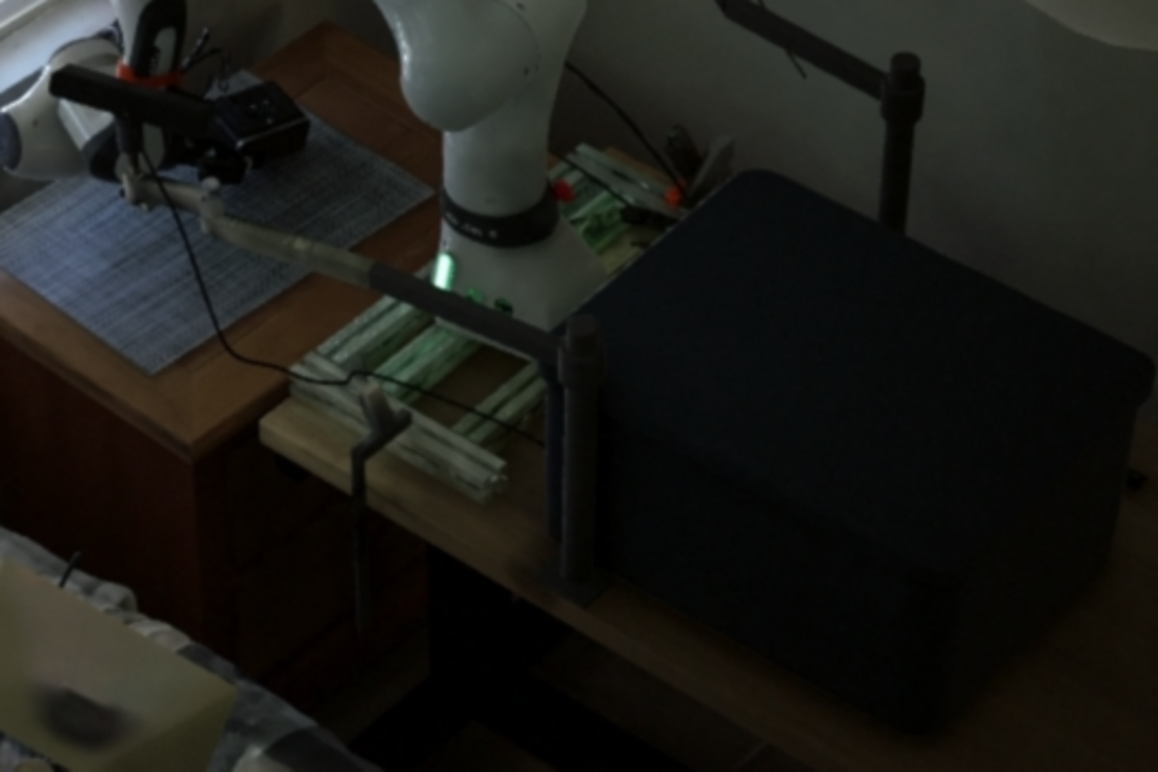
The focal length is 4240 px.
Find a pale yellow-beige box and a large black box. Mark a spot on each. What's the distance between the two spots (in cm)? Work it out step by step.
Pale yellow-beige box: pixel (53, 649), depth ≈ 383.2 cm
Large black box: pixel (926, 493), depth ≈ 406.3 cm
Gap in the image plane ≈ 82.4 cm
Depth gap = 406.3 − 383.2 = 23.1 cm
Distance = √(gap in the image plane² + depth gap²) = √(82.4² + 23.1²) = 85.6 cm
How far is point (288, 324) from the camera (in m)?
4.805
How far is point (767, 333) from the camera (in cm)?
423.6
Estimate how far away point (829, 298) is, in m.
4.277
